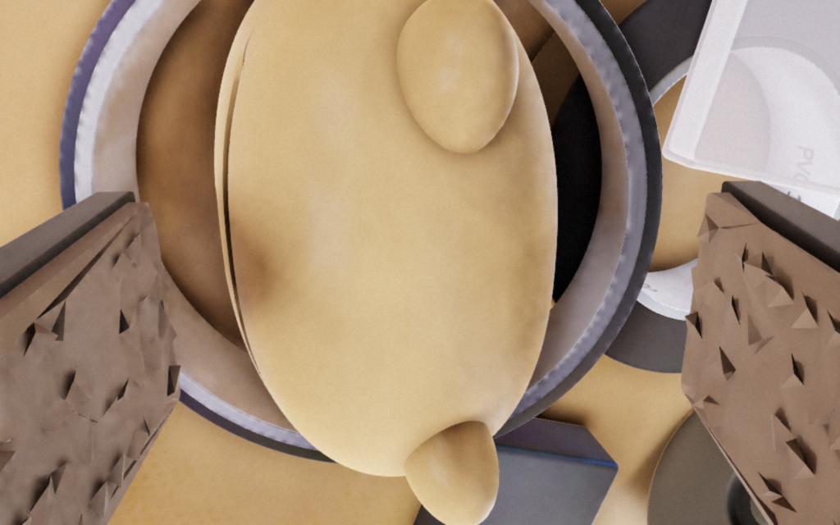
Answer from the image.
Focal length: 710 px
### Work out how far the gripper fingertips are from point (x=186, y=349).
about 4.5 cm

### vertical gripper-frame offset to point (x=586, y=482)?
5.5 cm down

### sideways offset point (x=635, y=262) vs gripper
2.8 cm to the right

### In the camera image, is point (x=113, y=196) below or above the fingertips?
above

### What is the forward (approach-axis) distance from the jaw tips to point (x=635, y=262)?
about 1.5 cm

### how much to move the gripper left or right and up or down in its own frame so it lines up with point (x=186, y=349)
3.6 cm to the left / 1.8 cm down

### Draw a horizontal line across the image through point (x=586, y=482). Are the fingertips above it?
yes

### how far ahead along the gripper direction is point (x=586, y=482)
about 3.7 cm

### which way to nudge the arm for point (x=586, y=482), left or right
right

